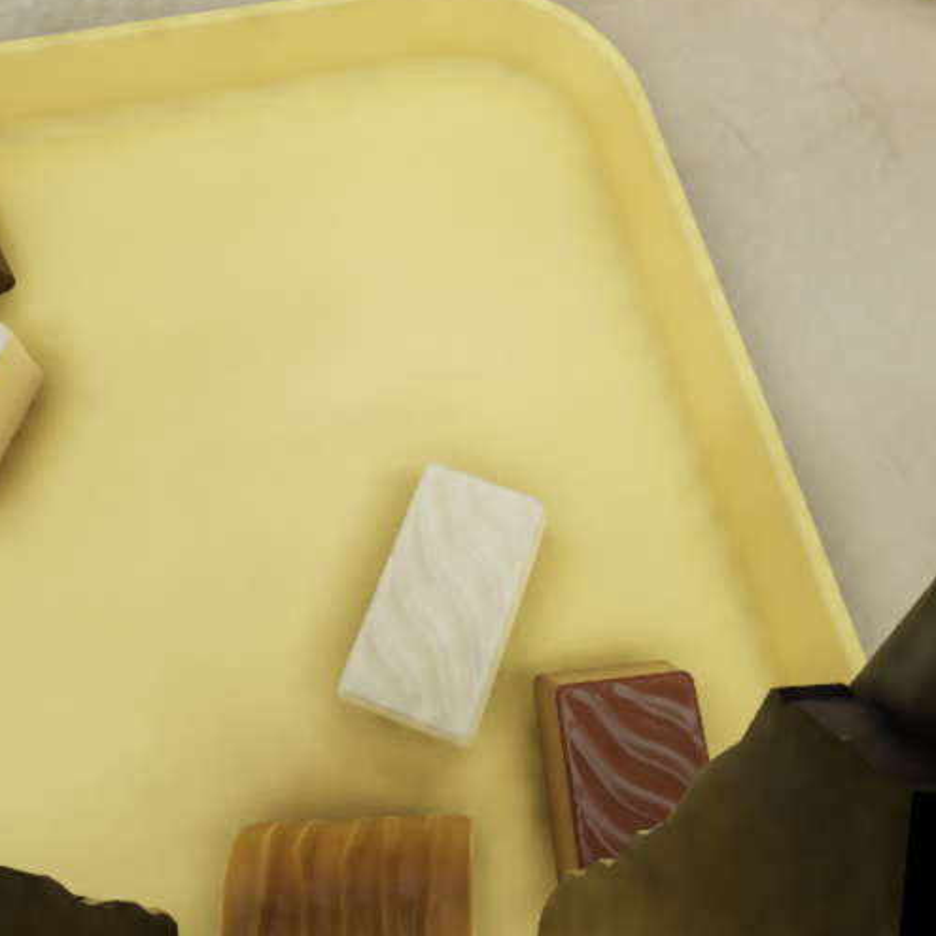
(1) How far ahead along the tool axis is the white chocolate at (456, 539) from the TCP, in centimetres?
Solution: 3.0
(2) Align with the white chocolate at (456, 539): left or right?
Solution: right
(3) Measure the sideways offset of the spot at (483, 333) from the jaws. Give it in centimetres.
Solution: right by 1.5
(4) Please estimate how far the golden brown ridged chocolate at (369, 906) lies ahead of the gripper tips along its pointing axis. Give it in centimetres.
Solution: 0.9
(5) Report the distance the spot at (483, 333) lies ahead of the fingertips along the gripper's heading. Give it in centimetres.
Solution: 5.8
